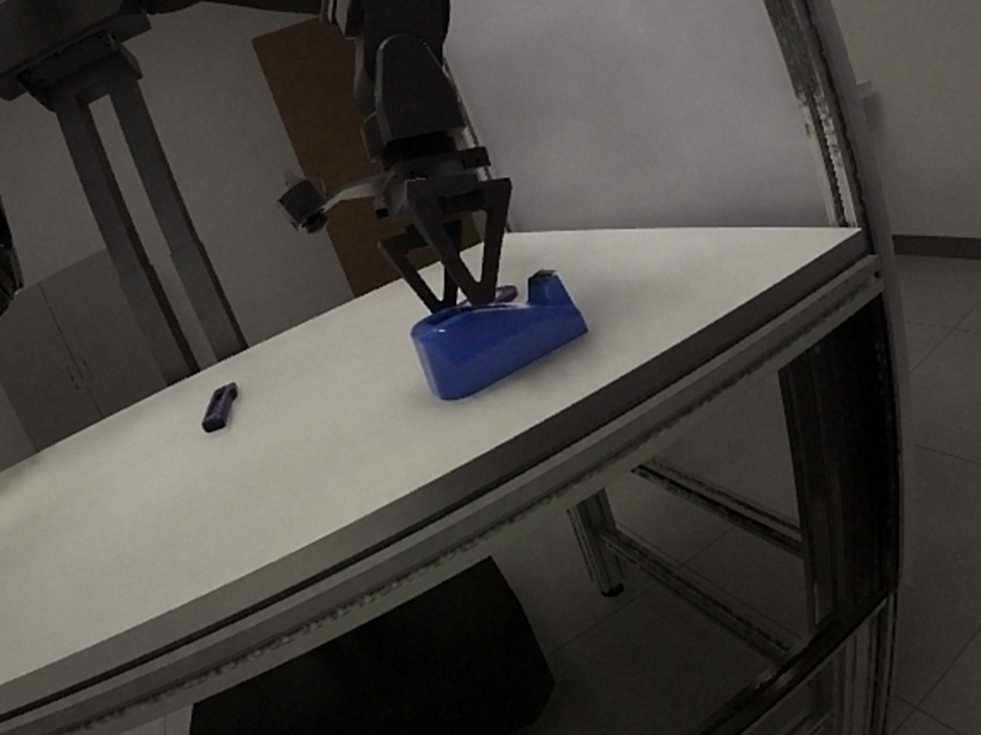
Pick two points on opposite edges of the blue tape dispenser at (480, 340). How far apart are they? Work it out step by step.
Real size: about 11.8 cm
Edge pixels: (422, 369), (569, 296)
Size in the image = sqrt((569 - 422)^2 + (369 - 296)^2) = 164 px
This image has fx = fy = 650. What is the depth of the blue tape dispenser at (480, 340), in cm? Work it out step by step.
Distance = focal length * real size / size in the image = 650 * 11.8 / 164 = 46.8 cm
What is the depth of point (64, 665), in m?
0.280
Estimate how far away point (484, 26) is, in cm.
88.4
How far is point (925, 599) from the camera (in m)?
0.849
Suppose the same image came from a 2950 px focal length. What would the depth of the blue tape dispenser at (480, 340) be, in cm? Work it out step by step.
Distance = focal length * real size / size in the image = 2950 * 11.8 / 164 = 212.3 cm
